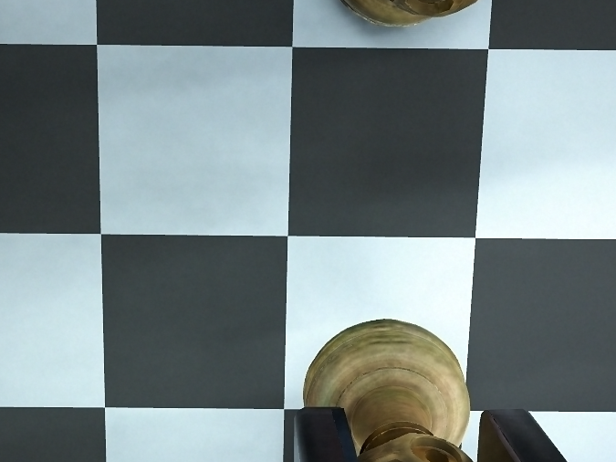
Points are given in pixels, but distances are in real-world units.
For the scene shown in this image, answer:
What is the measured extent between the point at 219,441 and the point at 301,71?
8.4 cm

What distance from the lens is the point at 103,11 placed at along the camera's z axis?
225mm

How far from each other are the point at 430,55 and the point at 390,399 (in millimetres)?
78

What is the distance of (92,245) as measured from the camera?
0.24 metres

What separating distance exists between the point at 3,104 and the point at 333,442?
11.5cm

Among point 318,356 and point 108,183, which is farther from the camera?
point 108,183

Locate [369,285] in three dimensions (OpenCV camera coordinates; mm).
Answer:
(13, 12, 242)

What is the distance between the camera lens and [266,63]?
0.23m

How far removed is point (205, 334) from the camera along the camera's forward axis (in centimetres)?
24.3

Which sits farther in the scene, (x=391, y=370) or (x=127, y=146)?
(x=127, y=146)

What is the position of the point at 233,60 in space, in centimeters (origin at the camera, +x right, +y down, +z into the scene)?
(-1.5, -3.5, 22.9)

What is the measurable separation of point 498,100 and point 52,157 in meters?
0.09

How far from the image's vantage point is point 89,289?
239mm

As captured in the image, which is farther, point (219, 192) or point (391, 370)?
point (219, 192)

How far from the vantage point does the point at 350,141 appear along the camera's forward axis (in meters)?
0.23

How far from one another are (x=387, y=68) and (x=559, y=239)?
0.171ft

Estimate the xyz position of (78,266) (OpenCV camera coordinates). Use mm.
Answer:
(-49, 7, 238)

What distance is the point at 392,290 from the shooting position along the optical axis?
24.3 cm

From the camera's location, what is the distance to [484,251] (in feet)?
0.79

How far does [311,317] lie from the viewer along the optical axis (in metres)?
0.24
